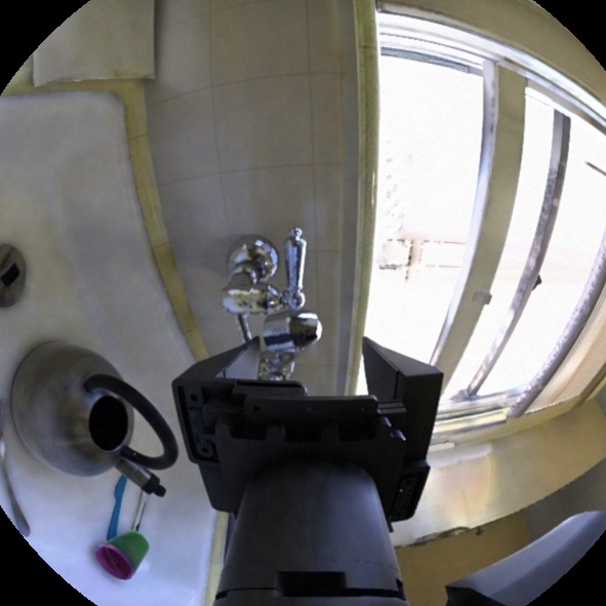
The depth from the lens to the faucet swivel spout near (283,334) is 165 mm.
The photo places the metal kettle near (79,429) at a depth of 184 mm.
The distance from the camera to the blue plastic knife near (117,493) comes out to 298 mm.
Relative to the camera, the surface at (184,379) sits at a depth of 101 mm.
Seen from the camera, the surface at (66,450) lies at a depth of 164 mm.
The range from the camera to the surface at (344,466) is 81 mm.
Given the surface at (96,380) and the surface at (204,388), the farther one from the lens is the surface at (96,380).
